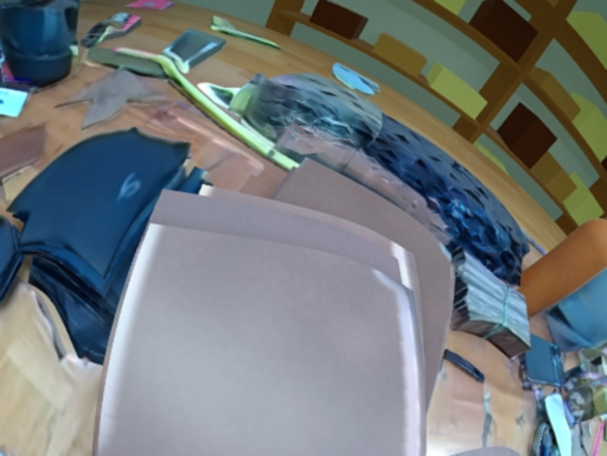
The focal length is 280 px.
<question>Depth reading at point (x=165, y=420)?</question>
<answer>81 mm</answer>
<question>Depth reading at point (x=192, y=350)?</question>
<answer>104 mm</answer>
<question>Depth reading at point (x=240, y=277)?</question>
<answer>135 mm</answer>
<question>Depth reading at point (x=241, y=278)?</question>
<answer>134 mm</answer>
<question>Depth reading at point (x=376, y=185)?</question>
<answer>290 mm</answer>
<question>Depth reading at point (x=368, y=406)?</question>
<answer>115 mm</answer>
